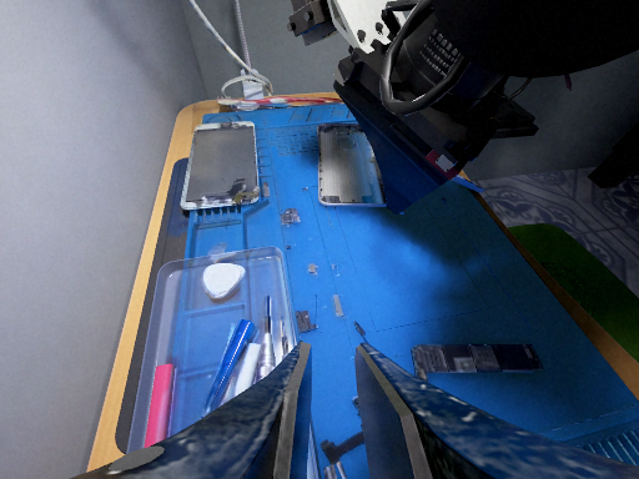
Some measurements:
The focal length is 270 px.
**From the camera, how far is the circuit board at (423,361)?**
7.3 inches

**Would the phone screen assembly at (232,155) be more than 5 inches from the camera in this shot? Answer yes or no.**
yes

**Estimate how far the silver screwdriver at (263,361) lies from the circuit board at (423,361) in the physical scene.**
4.3 inches

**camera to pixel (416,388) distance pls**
2.2 inches

